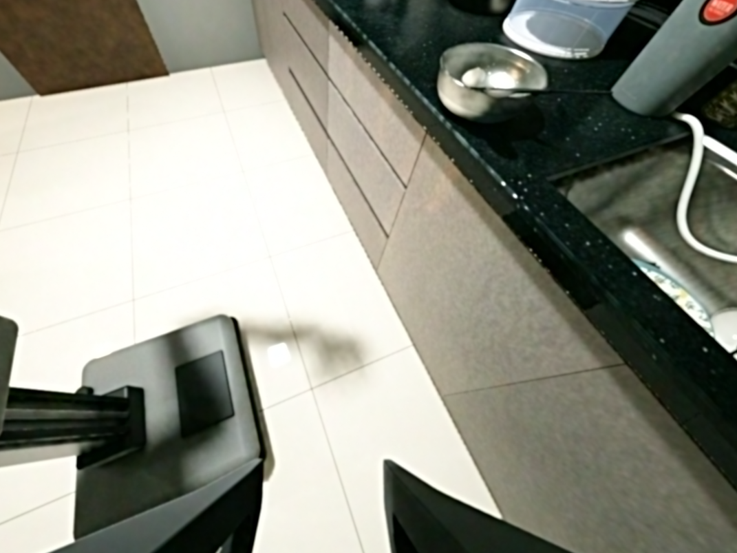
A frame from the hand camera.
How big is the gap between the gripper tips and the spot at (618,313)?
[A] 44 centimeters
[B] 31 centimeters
[A] 44 centimeters
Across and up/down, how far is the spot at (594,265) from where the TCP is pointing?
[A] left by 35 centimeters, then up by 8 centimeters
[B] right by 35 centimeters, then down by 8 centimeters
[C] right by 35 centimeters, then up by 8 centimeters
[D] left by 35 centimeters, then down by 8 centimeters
[C] right by 35 centimeters, then up by 8 centimeters
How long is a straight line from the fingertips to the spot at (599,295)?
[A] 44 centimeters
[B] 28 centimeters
[A] 44 centimeters
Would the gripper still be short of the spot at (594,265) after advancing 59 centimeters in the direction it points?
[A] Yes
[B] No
[B] No
